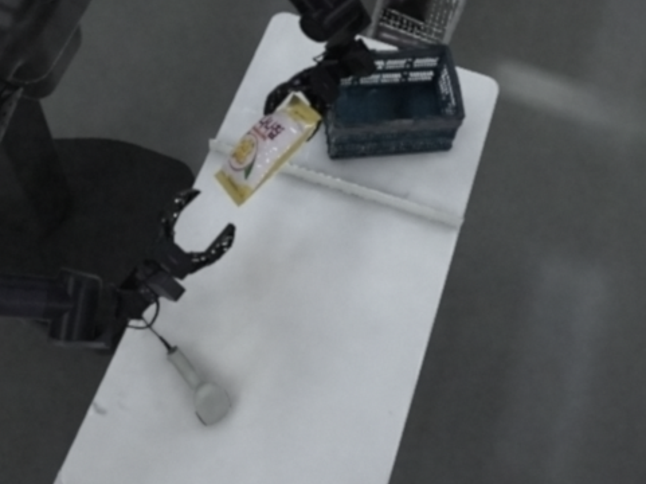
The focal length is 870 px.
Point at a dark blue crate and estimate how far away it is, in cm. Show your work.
Position in the image: (368, 113)
Endpoints: (389, 49), (397, 155)
Span in the image = √((397 - 389)² + (155 - 49)²) = 106 px
Actual span ≈ 24.9 cm
Depth = focal length × actual span / span in the image = 870 × 24.9 / 106 = 204.4 cm
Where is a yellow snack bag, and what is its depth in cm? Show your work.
Position in the image: (262, 155)
Endpoints: (225, 189), (308, 106)
Span in the image = √((308 - 225)² + (189 - 106)²) = 117 px
Actual span ≈ 22.7 cm
Depth = focal length × actual span / span in the image = 870 × 22.7 / 117 = 168.8 cm
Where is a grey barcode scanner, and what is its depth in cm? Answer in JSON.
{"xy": [208, 412], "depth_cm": 167.8}
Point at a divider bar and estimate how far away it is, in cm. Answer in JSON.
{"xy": [451, 221], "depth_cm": 196.8}
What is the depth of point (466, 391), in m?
2.557
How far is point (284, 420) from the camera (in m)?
1.735
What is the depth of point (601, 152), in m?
3.010
